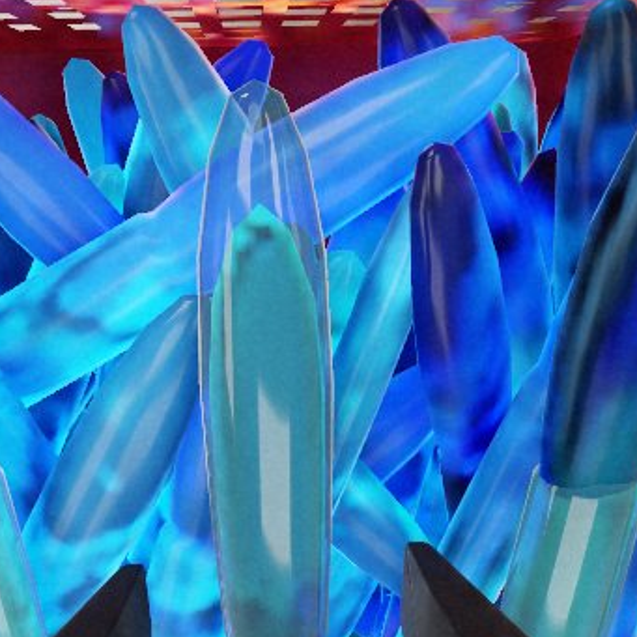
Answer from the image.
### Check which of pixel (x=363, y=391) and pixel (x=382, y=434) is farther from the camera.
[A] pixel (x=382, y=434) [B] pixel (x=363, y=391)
[A] pixel (x=382, y=434)

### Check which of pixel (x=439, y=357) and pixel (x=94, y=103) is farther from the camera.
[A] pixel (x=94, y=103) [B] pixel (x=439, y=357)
[A] pixel (x=94, y=103)

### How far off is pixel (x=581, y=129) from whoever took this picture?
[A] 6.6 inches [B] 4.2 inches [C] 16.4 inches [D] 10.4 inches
[B] 4.2 inches

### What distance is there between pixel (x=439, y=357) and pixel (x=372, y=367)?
0.4 inches.

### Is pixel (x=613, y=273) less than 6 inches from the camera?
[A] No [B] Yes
[B] Yes

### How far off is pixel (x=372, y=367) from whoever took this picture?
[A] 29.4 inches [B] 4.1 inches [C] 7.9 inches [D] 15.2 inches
[B] 4.1 inches

